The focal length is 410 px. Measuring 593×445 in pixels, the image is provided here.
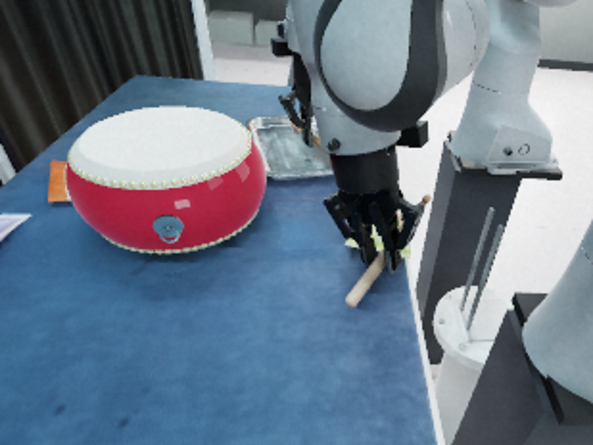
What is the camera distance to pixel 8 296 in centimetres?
55.3

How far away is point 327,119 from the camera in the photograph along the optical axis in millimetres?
419

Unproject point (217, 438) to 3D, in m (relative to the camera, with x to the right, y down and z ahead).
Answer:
(-0.062, 0.193, 0.386)

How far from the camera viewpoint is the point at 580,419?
1.115 feet

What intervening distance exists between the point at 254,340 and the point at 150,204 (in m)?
0.195

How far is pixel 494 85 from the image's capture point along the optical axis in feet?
2.233

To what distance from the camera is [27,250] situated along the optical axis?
2.028 ft

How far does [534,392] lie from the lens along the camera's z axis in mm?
387

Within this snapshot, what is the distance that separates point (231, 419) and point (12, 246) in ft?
1.288

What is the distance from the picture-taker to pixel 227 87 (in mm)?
1102

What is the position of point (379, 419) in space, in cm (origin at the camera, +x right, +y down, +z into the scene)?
(8.3, 18.9, 37.9)

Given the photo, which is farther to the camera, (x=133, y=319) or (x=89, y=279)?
(x=89, y=279)

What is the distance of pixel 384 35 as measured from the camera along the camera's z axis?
0.258 meters

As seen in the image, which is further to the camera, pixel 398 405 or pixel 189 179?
pixel 189 179

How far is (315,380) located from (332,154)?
0.237 metres

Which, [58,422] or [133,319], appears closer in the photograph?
[58,422]

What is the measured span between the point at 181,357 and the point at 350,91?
0.325 meters
